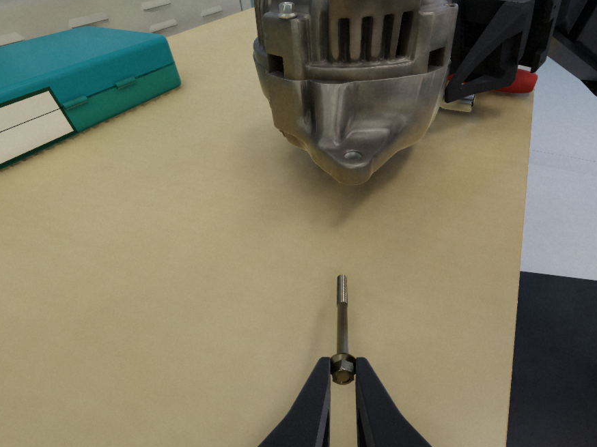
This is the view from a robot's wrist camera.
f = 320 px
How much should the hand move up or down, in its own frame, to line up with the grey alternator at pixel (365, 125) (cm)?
up 6.7

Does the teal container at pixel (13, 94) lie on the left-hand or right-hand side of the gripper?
left

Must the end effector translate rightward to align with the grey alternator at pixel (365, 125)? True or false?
True

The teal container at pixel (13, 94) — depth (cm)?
28.1

